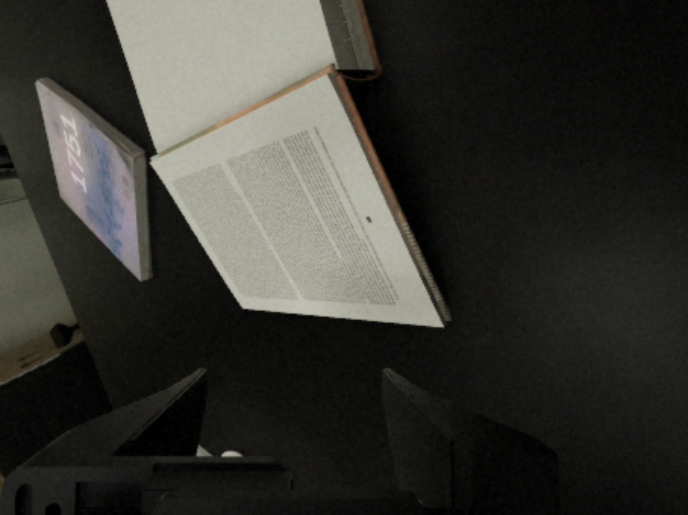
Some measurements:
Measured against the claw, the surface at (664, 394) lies right.
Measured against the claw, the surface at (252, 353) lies left.
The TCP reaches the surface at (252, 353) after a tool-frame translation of 5 cm left, 6 cm down and 34 cm forward.
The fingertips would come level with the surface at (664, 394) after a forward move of 4 cm.
